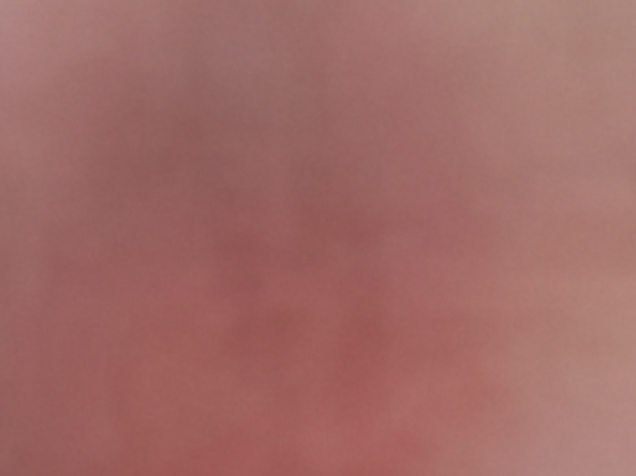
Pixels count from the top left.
**I'd like the distance from the camera to the spot at column 341, row 437. Reply in plain English.**
The distance between the camera and the spot at column 341, row 437 comes out to 16.3 cm.

**How far is the spot at column 308, row 384 from where the picture was taken? Reply in plain English.**
The spot at column 308, row 384 is at a depth of 16.1 cm.

**What distance is the spot at column 389, row 38 from the camera at? Reply in plain English.**
The camera sees the spot at column 389, row 38 at a depth of 15.5 cm.

**Camera distance of the spot at column 301, row 264? Reply in plain English.**
As far as I can tell, the spot at column 301, row 264 is 15.9 cm from the camera.

